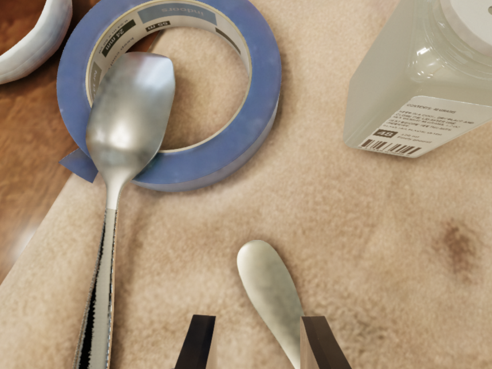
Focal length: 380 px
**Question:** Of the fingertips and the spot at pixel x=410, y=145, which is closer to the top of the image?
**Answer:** The spot at pixel x=410, y=145

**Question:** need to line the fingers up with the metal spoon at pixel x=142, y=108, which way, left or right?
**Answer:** Left

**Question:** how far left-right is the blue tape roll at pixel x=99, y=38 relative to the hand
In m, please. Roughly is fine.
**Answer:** Left 0.08 m

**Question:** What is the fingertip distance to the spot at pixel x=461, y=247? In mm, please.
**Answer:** Around 124 mm

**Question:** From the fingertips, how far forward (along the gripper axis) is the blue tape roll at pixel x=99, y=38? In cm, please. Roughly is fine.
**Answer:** Around 8 cm

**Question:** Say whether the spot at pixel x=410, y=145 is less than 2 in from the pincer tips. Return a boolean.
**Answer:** False

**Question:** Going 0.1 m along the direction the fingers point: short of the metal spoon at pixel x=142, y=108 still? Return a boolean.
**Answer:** False

